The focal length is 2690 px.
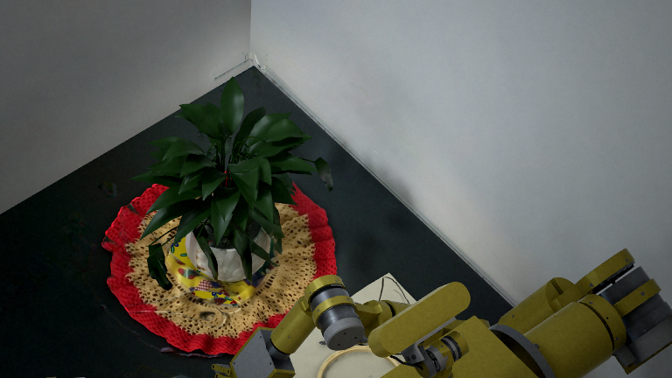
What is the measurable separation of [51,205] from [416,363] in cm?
120.7

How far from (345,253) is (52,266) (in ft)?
1.673

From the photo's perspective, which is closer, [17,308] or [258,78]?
[17,308]

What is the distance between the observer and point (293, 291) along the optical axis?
4.648 m

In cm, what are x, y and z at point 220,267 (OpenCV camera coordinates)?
(-19.7, 13.4, 460.7)

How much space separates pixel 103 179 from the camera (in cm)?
478.8

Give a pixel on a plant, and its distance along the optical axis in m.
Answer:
(253, 180), 4.388 m

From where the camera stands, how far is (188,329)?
180.65 inches

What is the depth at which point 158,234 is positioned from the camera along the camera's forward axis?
471.1 cm

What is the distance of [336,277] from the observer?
163.41 inches

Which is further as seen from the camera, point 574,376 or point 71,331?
point 71,331

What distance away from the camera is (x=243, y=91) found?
16.183 ft

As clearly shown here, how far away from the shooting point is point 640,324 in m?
4.031

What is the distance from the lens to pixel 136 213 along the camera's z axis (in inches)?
186.12

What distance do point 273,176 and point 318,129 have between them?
297 mm

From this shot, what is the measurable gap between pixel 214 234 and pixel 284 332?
1.104 feet

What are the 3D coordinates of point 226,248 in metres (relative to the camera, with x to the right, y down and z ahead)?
(-0.189, 0.101, 4.615)

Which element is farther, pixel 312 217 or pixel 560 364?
pixel 312 217
